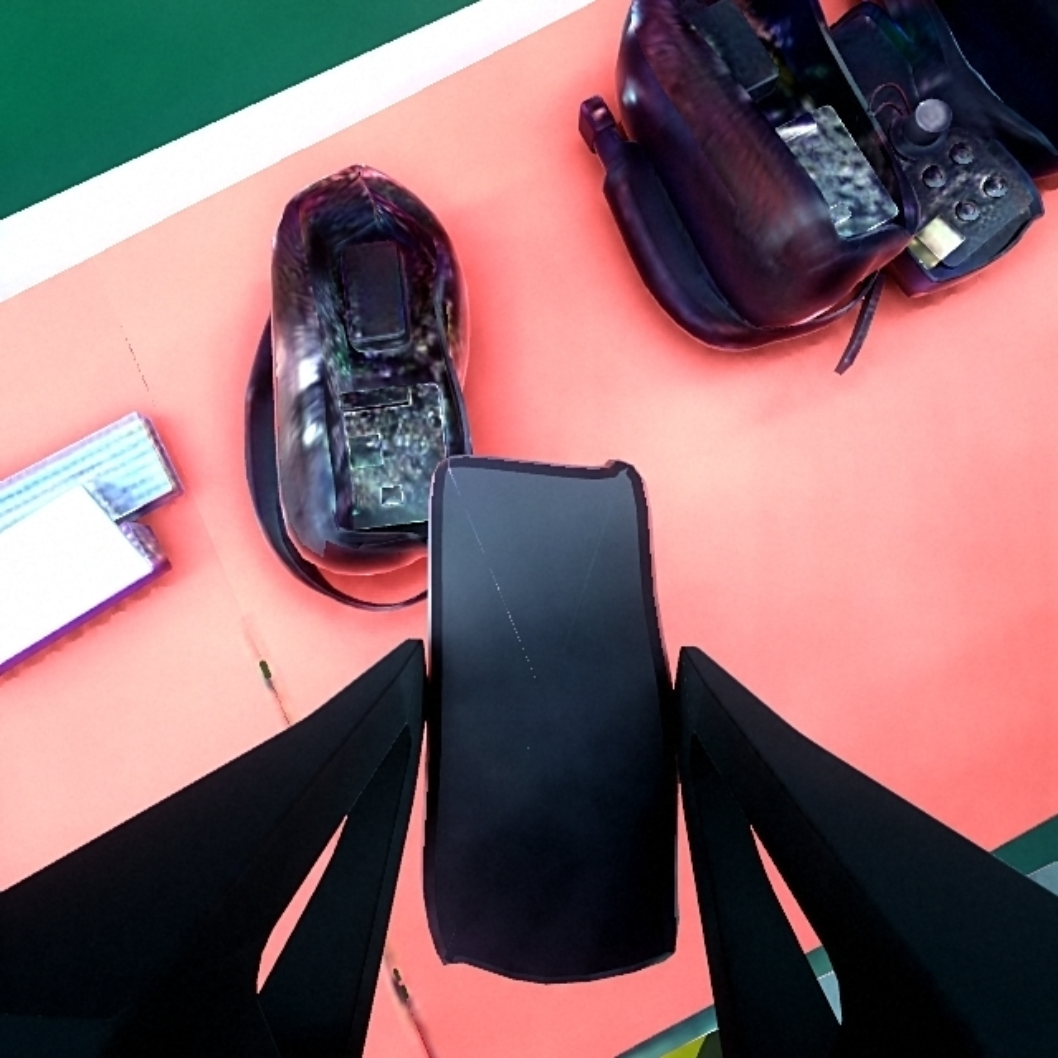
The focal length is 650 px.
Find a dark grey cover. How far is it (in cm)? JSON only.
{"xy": [513, 724], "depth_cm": 10.7}
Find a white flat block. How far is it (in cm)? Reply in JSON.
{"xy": [81, 559], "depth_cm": 19.3}
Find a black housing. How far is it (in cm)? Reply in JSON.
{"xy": [797, 169], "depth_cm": 16.5}
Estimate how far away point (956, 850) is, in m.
0.055
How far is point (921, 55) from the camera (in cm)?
19.8
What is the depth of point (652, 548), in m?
0.117
